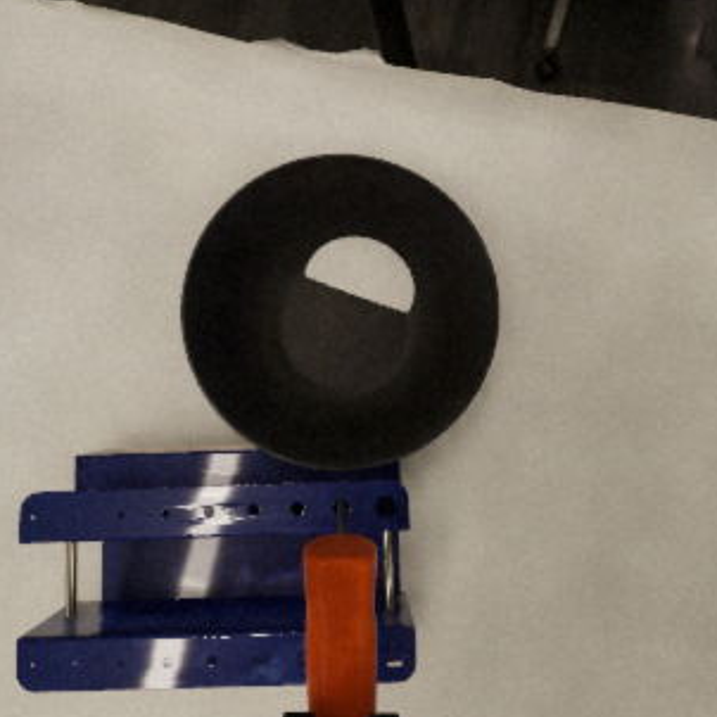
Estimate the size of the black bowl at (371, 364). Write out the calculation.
True size ≈ 17.4 cm
Edge pixels: (181, 312), (498, 312)
Apparent size = 498 − 181 = 317 px
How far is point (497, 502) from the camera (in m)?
0.32
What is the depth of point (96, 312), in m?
0.33
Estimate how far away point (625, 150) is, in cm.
31.2
